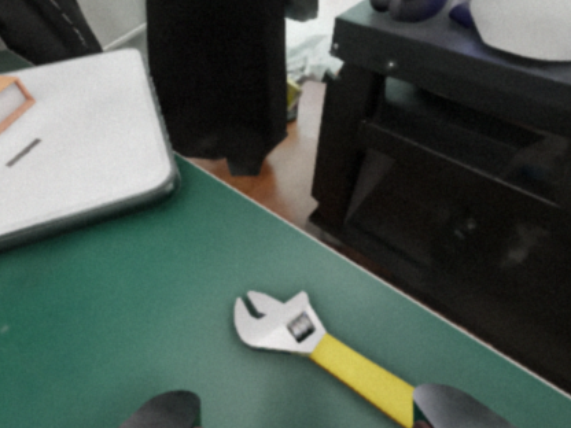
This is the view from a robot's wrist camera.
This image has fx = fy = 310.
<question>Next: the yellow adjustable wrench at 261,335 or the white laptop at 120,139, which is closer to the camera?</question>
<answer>The yellow adjustable wrench, it seems.</answer>
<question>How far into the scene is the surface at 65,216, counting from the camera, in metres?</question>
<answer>Roughly 0.247 m.</answer>
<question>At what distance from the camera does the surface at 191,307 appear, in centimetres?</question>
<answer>22.7 cm.</answer>
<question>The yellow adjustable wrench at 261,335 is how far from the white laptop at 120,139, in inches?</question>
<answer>Close to 9.2 in.</answer>
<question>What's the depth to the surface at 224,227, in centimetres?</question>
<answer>Roughly 27.1 cm.</answer>
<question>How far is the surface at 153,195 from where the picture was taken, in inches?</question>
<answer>About 10.3 in.</answer>
